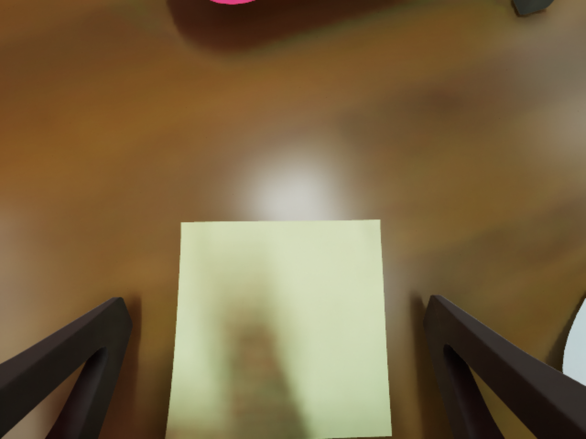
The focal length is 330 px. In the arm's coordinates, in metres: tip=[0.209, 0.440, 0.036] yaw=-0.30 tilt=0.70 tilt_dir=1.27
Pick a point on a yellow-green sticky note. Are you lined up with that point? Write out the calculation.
Yellow-green sticky note: pixel (300, 309)
Where the gripper would land if lowered vertically: (278, 305)
Gap right in the picture ≈ 0.008 m
Gap up in the picture ≈ -0.002 m
Picture right, in the arm's axes = (cos(yaw), sin(yaw)) = (cos(-0.30), sin(-0.30)) = (0.955, -0.296)
Picture up, in the arm's axes = (-sin(yaw), cos(yaw)) = (0.296, 0.955)
Move = gap right × picture right + gap up × picture up = 0.008 × (0.955, -0.296) + (-0.002) × (0.296, 0.955) = (0.007, -0.004) m
New position = tip + move = (0.209, 0.440) + (0.007, -0.004) = (0.216, 0.436) m
Length of the move = √(0.007² + (-0.004)²) = 0.008 m
Lined up (within 0.02 m)? 0.008 < 0.02, so yes
